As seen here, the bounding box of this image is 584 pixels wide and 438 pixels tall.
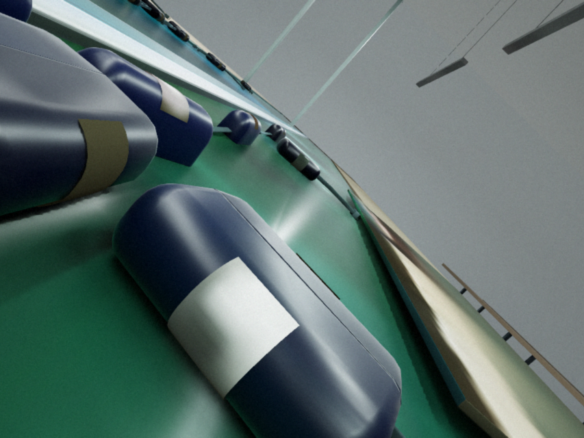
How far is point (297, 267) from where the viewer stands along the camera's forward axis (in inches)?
4.88

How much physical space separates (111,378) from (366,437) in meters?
0.052

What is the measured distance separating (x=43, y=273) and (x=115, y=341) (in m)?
0.022

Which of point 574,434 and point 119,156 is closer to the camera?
point 119,156

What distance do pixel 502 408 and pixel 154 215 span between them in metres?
0.251

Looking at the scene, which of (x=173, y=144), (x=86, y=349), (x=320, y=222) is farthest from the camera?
(x=320, y=222)

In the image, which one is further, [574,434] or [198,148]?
[574,434]

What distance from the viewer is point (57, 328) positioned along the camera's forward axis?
7.8 centimetres

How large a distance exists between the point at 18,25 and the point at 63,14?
0.620ft

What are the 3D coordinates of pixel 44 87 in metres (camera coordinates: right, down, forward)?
(-0.056, -0.029, 0.090)

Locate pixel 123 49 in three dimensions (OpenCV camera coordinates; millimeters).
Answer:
(-138, -139, 329)

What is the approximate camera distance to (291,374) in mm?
86

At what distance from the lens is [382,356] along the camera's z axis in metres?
0.116

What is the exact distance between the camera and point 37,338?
74mm

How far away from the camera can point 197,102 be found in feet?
1.534

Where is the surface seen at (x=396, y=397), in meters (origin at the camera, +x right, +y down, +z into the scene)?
(0.026, 0.045, 0.101)

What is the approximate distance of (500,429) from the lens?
0.201m

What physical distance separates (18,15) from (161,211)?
122 millimetres

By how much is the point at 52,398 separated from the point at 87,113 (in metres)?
0.066

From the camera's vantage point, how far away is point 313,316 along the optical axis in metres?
0.102

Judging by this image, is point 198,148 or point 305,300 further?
point 198,148

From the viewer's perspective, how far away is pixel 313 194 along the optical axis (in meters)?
0.598

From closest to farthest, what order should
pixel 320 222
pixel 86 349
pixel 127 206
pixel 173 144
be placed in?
pixel 86 349
pixel 127 206
pixel 173 144
pixel 320 222
